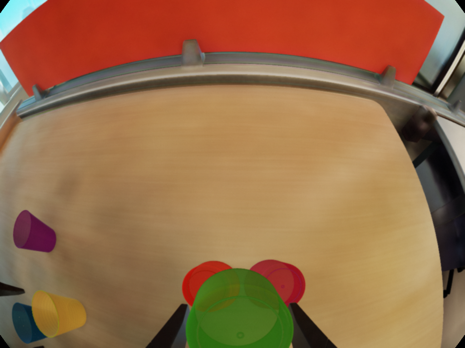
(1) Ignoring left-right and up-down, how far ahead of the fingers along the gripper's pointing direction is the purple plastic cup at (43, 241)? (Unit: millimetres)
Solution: 110
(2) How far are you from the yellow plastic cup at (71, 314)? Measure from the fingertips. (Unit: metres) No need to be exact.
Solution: 0.29
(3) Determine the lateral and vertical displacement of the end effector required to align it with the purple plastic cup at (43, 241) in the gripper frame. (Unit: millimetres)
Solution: left 363, down 85
